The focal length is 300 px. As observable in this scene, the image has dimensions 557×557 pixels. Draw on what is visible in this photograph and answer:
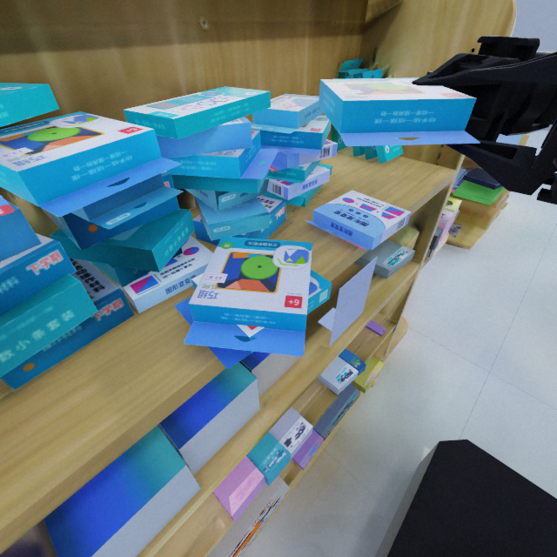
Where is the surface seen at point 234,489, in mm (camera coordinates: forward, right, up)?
(610, -90, -434)

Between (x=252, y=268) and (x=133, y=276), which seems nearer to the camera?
(x=252, y=268)

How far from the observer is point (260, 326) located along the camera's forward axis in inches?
11.62

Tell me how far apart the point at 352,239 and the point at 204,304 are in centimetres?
26.5

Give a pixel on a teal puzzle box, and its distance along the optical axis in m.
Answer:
[352, 109], 0.252 m

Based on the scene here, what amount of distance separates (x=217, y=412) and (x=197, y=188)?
1.021ft

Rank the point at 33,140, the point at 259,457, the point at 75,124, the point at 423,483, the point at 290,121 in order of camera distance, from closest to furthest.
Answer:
the point at 33,140 → the point at 75,124 → the point at 290,121 → the point at 259,457 → the point at 423,483

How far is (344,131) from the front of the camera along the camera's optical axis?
0.864 ft

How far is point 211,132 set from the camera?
1.127ft

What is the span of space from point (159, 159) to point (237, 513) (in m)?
0.663

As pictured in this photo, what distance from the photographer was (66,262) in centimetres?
27.5

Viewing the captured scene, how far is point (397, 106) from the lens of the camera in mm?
252

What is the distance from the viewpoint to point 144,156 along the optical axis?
27.2 cm

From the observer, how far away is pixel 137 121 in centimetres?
31.8

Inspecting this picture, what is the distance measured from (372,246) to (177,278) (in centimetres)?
27.5

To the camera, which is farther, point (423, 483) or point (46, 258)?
point (423, 483)

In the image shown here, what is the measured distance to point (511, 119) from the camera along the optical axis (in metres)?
0.336

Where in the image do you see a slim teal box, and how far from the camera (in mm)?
(180, 118), 295 mm

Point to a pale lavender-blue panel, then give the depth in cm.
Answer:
(347, 313), 61.8 cm

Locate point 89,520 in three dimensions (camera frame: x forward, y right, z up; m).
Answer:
(0.330, -0.211, -0.269)
